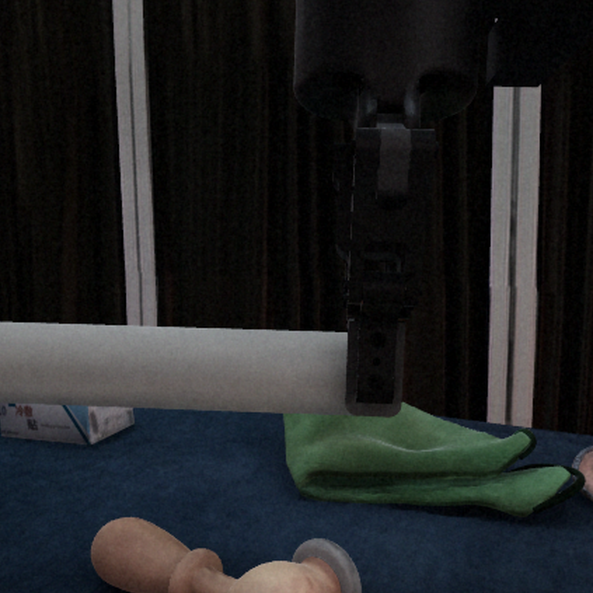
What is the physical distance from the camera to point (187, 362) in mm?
227

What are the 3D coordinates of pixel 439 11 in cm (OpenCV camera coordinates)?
(5.0, -10.0, 19.7)

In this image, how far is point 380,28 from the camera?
19.5 cm

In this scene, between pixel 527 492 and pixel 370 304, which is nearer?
pixel 370 304

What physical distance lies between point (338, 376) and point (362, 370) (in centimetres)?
1.6

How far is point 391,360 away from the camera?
0.207 meters

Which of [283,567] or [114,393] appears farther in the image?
[114,393]

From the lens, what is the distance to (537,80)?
0.857 ft

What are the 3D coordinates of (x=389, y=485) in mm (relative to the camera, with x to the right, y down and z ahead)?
(59, 122, 351)

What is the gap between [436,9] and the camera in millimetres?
196

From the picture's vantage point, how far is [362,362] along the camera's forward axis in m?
0.208

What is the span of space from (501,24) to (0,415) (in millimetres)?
467

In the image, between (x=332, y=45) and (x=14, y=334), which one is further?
(x=14, y=334)

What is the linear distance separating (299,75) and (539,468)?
0.928ft

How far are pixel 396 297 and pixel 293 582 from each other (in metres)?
0.107

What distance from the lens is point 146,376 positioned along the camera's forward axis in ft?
0.745

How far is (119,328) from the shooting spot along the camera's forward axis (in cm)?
24.0

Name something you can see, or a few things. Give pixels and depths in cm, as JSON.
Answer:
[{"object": "green cloth", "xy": [446, 456], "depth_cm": 35.1}]
